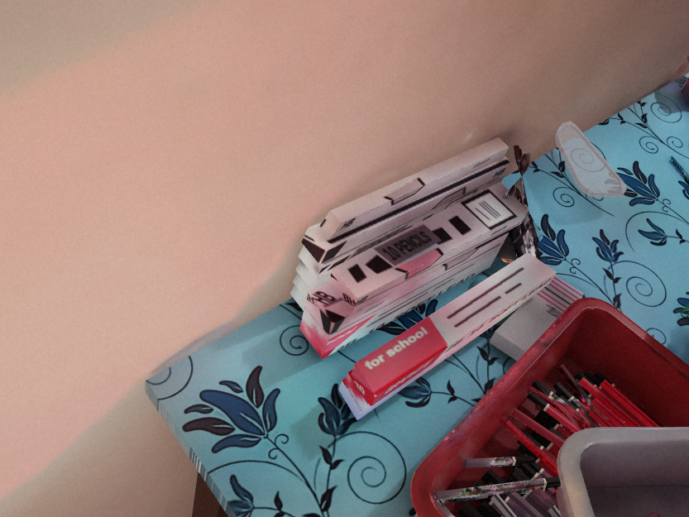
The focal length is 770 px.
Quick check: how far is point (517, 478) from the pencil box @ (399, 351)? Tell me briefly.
About 12.7 cm.
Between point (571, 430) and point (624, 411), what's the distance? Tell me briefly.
About 5.9 cm, straight-line.
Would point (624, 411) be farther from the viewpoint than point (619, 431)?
yes
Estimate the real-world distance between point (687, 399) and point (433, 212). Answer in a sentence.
I'd say 25.7 cm.
